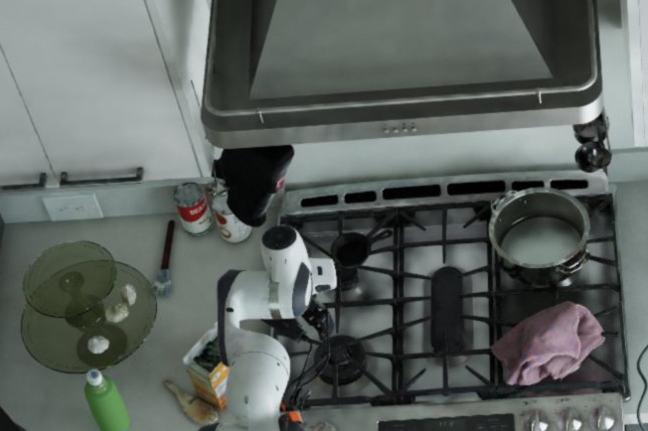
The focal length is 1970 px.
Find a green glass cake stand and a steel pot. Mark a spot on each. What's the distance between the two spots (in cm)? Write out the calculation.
Green glass cake stand: pixel (84, 285), depth ≈ 424.9 cm
Steel pot: pixel (536, 249), depth ≈ 441.6 cm
Gap across the image ≈ 98.1 cm
Depth gap = 441.6 - 424.9 = 16.7 cm
Total distance = √(gap across the image² + depth gap²) = √(98.1² + 16.7²) = 99.5 cm
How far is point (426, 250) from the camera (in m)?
4.545
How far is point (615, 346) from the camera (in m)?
4.296
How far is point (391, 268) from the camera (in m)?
4.523
